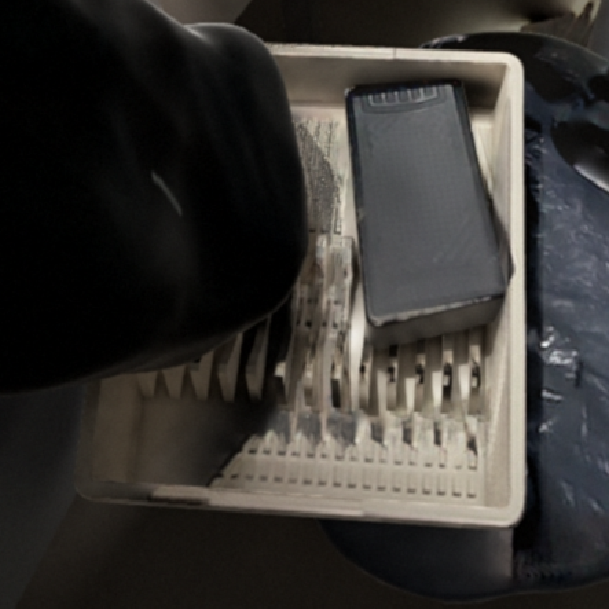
What is the width of the black box near (454, 253)?
1: 126 millimetres 2: 78 millimetres
Answer: 1: 126 millimetres
Looking at this photo, what's the depth of the black box near (454, 253)?
1: 1468 millimetres 2: 886 millimetres
Answer: 2: 886 millimetres
